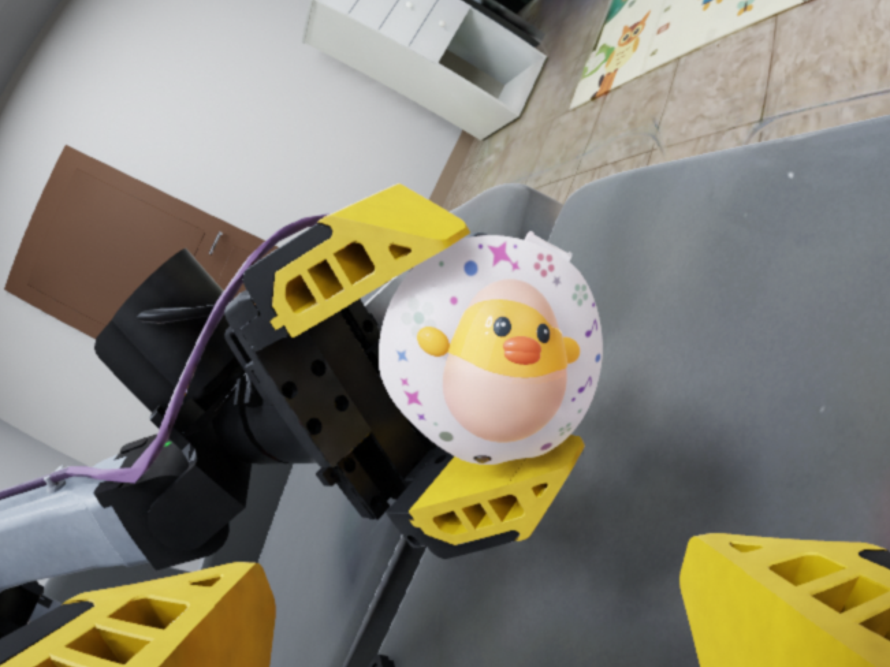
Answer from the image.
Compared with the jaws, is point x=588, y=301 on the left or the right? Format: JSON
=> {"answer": "right"}
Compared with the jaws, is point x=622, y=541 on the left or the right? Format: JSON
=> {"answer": "right"}
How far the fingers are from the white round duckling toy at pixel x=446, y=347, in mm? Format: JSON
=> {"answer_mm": 65}
